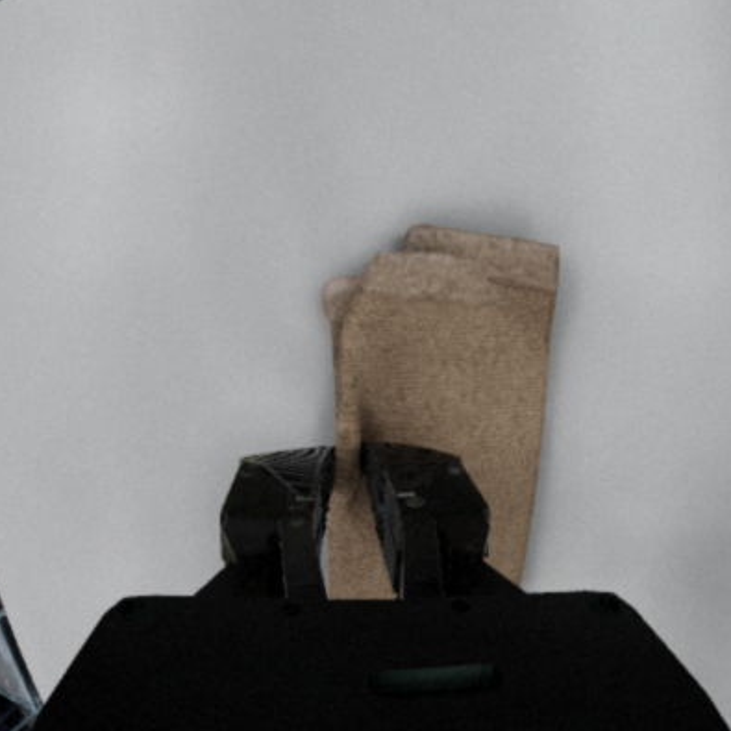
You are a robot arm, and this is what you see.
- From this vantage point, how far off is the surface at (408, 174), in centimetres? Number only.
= 19.7
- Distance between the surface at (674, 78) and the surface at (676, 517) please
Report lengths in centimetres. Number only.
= 20.3
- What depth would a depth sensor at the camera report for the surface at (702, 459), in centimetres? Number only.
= 20.5
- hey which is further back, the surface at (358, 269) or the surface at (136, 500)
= surface at (136, 500)
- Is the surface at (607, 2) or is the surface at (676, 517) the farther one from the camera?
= surface at (676, 517)
